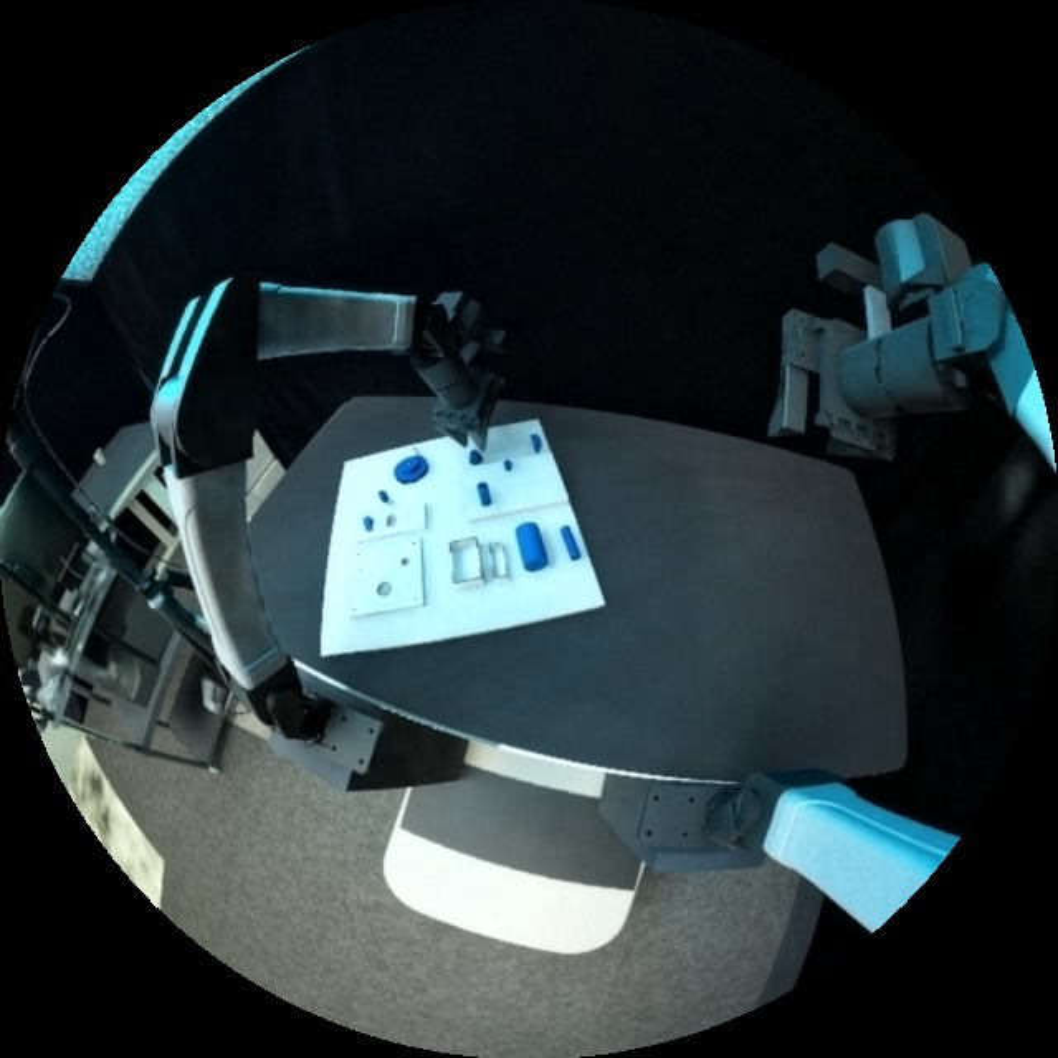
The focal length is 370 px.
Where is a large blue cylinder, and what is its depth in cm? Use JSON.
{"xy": [528, 538], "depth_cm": 46.9}
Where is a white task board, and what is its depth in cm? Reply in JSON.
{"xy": [420, 584], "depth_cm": 46.5}
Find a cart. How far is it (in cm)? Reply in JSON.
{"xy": [199, 688], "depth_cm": 107.7}
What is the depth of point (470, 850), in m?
0.658
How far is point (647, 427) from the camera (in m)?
0.648
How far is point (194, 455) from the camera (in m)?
0.152
